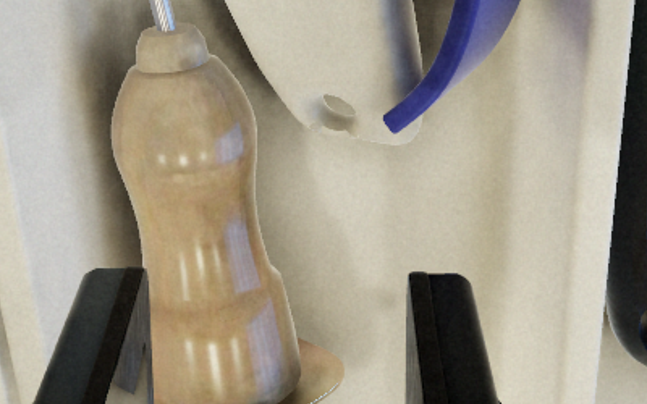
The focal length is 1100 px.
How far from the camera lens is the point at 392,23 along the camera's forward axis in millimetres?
175

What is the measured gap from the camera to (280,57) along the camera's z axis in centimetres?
18.4

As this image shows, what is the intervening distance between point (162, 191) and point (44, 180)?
0.064ft

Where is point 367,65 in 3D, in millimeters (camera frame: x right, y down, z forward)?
(7, -22, 179)

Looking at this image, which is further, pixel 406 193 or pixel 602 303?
pixel 406 193

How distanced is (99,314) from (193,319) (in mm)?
92

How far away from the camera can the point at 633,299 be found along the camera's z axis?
0.204 m

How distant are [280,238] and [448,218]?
33 mm

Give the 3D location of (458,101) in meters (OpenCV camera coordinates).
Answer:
(0.025, -0.019, 0.205)

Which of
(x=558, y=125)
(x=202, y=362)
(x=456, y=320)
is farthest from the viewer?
(x=202, y=362)

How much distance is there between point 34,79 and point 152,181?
2.6 centimetres

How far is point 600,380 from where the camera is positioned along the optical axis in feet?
0.773

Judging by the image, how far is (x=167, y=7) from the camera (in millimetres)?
184

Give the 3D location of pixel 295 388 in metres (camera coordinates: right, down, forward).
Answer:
(-0.005, 0.035, 0.206)

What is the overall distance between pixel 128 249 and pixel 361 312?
4.9 centimetres

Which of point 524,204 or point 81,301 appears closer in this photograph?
point 81,301

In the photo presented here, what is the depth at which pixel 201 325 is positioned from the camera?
0.631 feet

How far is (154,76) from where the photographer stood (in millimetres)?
183

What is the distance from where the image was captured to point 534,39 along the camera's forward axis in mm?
182

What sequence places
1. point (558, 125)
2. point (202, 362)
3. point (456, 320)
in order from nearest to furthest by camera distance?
point (456, 320), point (558, 125), point (202, 362)

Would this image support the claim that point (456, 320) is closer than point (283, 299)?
Yes

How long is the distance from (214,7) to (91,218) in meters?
0.046

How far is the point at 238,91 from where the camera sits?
0.619 ft
